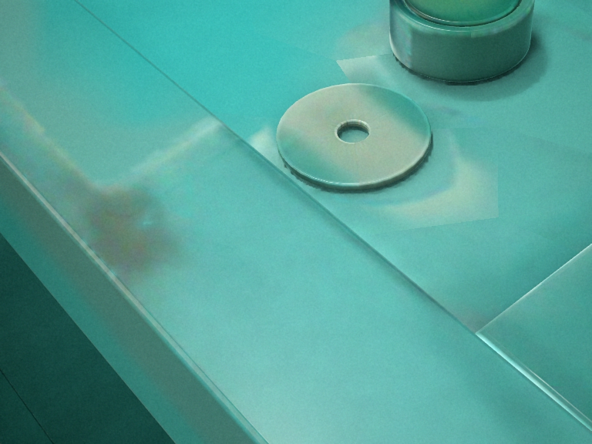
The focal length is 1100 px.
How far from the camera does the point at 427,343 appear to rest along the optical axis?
0.711ft

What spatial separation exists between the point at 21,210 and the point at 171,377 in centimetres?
7.1

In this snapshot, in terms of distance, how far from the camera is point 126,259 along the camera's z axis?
0.240 meters

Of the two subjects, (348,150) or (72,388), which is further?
(72,388)

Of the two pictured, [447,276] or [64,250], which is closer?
[447,276]

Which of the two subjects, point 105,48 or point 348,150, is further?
point 105,48

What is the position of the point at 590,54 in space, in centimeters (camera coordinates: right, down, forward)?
(7.7, -4.4, 28.8)

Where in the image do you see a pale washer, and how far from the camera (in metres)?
(318, 137), 0.269 metres

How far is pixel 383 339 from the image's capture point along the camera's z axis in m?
0.218

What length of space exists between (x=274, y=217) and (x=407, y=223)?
30mm

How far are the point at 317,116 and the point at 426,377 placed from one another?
0.087 m

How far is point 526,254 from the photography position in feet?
0.791

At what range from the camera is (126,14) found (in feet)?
1.035

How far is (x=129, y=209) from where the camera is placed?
251 millimetres

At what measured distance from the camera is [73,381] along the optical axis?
1.106 metres

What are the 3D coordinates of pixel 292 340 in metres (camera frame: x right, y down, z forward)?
(-0.001, 0.024, 0.220)

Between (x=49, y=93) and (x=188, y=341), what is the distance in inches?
3.73

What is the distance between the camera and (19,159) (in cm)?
26.7
